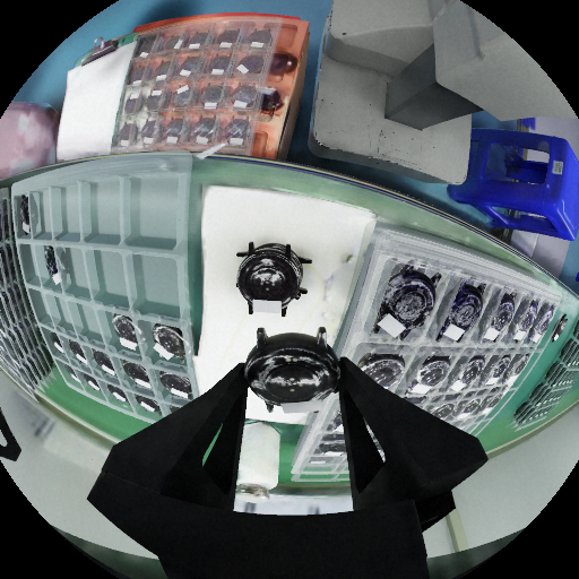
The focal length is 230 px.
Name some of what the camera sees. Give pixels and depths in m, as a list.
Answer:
- compartment tray (129,248): 0.151 m
- blue plastic stool (510,195): 0.452 m

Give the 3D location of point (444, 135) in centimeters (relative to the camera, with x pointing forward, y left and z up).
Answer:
(46.6, -45.9, 45.6)

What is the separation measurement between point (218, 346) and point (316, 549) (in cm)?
20.3

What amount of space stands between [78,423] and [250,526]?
72.4cm

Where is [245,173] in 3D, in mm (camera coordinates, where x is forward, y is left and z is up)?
(149, 31, 83)

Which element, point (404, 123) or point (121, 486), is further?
point (404, 123)

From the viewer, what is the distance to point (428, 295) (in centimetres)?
13.3

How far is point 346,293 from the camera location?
0.186m

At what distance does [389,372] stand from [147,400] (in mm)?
292

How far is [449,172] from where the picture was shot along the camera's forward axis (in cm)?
51.5

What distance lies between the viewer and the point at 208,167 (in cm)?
14.7

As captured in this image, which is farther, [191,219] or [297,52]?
[297,52]

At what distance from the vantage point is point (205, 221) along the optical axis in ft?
0.530

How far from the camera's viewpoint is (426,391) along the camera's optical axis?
0.571 feet

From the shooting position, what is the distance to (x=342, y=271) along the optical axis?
0.178 m

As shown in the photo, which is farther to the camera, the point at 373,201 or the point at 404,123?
the point at 404,123

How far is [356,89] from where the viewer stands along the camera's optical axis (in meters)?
0.435

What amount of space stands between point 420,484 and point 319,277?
15.9 centimetres
